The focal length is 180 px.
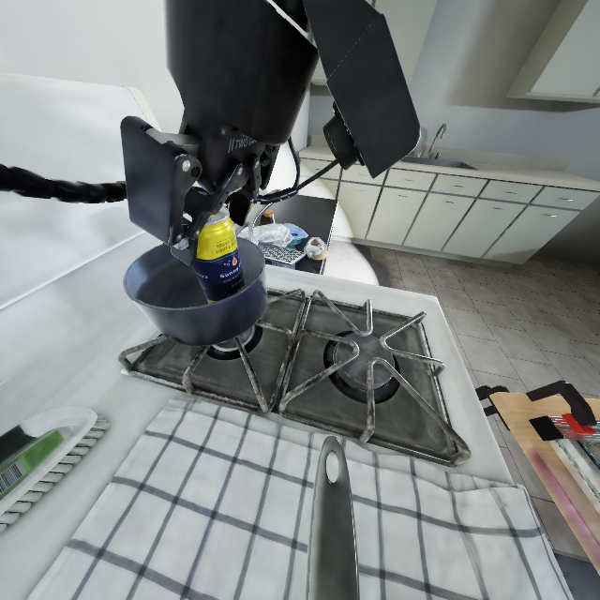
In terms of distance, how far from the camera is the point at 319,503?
100mm

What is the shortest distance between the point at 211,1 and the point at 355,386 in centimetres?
33.9

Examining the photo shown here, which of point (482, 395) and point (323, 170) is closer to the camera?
point (323, 170)

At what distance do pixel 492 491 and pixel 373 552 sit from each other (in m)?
0.13

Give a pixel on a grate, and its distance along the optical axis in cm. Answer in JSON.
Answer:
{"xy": [417, 318], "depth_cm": 30.7}

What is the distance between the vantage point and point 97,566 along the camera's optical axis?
0.14m

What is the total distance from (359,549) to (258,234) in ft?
2.60

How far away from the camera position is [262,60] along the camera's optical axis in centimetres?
8.4

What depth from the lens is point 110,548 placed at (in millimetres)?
150

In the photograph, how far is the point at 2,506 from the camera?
0.15 meters

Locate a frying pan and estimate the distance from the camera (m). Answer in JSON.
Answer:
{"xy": [336, 554], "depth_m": 0.089}

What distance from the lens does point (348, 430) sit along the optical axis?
0.734 ft

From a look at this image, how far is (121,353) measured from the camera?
0.775ft

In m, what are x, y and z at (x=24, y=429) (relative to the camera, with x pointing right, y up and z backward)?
(-0.234, -0.111, -0.156)

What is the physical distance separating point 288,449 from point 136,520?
14.1cm

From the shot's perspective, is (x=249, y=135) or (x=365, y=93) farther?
(x=249, y=135)

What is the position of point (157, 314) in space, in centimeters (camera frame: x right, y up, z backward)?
(-14.8, -1.5, -19.1)

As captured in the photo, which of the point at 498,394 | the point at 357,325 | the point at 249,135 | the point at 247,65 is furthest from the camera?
the point at 498,394

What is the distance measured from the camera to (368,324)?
0.955ft
